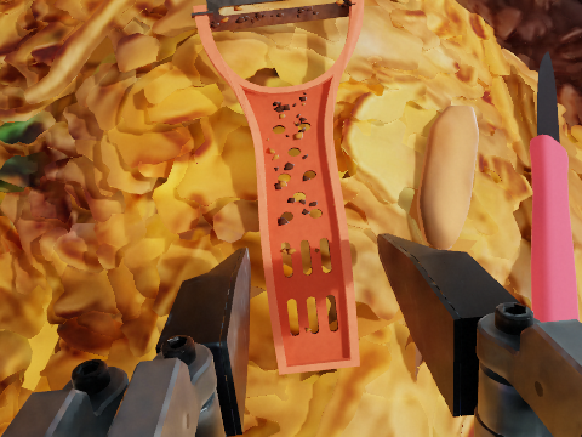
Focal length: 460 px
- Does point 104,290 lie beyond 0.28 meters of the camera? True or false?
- false
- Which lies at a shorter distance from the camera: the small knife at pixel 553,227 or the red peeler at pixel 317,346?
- the red peeler
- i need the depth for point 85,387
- about 0.06 meters
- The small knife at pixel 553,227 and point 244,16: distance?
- about 0.13 meters
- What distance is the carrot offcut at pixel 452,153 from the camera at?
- about 0.16 meters
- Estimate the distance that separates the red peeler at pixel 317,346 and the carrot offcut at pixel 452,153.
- about 0.08 meters
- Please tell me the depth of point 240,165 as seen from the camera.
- about 0.15 meters
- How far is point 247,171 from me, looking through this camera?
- about 0.15 meters
